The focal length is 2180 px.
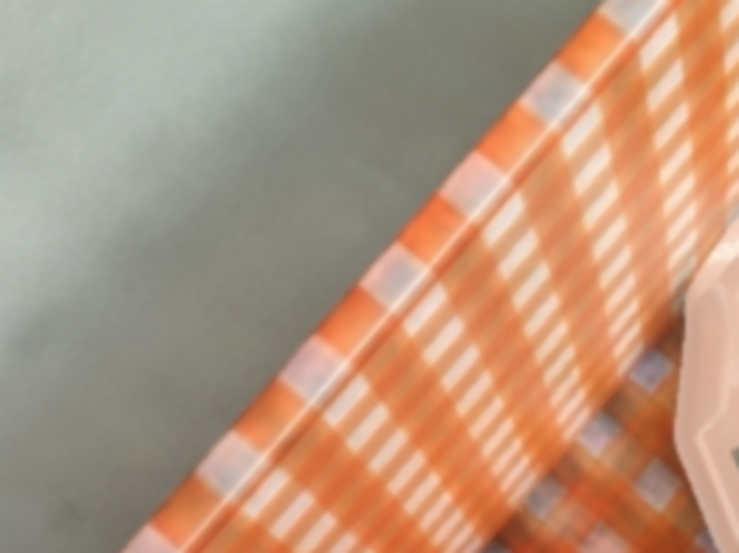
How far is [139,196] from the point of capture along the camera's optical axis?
29.1cm

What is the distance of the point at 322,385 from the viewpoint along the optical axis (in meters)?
0.187

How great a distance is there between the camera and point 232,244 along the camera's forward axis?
29.0 centimetres

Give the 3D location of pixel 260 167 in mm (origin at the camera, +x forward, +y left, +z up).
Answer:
(292, 15, 15)

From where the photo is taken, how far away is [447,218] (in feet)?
0.620

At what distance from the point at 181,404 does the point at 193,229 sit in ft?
0.077

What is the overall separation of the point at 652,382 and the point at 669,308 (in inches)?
0.46

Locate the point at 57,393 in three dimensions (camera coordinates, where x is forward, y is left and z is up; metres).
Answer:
(0.288, 0.041, -0.015)

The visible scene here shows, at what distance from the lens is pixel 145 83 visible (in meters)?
0.293

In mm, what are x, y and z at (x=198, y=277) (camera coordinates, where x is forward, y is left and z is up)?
(290, 23, 0)

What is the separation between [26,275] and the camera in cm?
29.0

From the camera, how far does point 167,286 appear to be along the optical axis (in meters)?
0.289

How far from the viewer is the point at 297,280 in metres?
0.289

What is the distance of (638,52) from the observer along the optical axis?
7.58 inches

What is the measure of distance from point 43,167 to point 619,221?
0.098m

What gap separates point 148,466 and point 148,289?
0.024m
